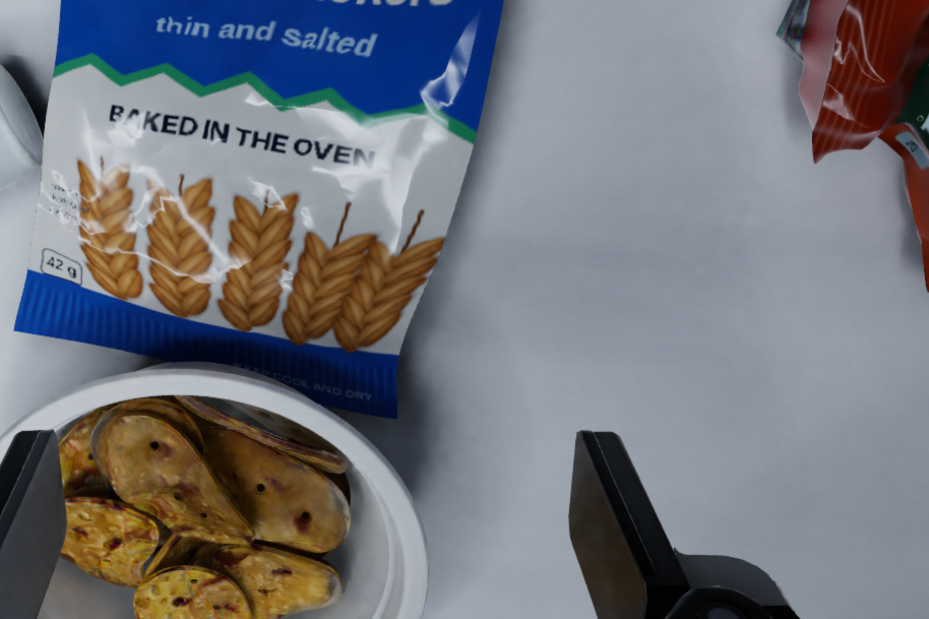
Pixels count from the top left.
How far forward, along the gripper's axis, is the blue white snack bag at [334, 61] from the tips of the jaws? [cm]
About 14.4 cm.
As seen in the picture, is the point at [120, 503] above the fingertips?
No.
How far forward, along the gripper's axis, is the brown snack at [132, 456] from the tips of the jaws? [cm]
About 13.4 cm.
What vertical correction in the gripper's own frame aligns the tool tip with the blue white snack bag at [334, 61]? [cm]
It's 3.3 cm up.
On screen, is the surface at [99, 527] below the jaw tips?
Yes.
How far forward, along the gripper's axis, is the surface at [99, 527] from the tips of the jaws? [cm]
About 13.6 cm.
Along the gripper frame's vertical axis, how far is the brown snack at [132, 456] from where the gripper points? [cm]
It's 10.0 cm down.
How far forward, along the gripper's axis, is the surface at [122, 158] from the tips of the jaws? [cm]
About 14.0 cm.
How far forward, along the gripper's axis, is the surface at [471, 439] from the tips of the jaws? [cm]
About 17.0 cm.
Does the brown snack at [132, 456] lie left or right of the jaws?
Hmm, left.
